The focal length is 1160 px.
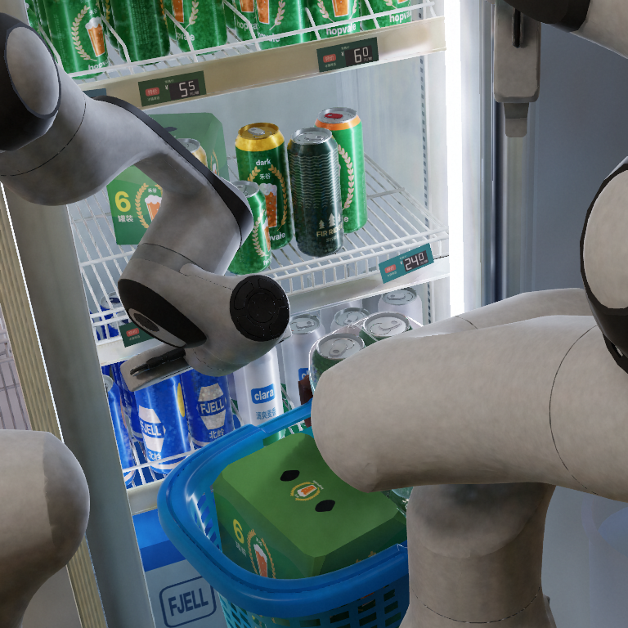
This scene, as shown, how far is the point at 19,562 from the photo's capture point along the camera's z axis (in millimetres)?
762

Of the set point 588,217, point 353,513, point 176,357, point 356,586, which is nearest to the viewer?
point 588,217

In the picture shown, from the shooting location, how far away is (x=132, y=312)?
4.019 feet

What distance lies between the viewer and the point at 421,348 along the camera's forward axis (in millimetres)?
805

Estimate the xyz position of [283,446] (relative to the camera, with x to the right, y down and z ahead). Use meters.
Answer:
(-0.035, 0.152, 1.333)

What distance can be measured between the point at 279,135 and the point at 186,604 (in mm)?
734

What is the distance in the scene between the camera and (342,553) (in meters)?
1.186

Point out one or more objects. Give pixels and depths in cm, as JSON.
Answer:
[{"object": "blue plastic basket", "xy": [202, 473], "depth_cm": 132.2}, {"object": "dark green can", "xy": [322, 208], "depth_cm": 152.8}]

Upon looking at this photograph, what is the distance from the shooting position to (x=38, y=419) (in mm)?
1365

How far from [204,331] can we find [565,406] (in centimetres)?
61.1

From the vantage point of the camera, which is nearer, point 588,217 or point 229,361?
point 588,217

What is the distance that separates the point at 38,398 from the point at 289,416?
29.7cm

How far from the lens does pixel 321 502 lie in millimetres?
1245

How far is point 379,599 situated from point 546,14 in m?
0.718

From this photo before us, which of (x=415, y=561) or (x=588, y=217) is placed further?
(x=415, y=561)

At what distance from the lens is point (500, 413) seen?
2.387ft

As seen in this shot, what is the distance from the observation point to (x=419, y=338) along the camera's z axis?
0.817 meters

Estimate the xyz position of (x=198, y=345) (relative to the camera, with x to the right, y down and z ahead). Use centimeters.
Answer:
(-12.3, 3.4, 124.1)
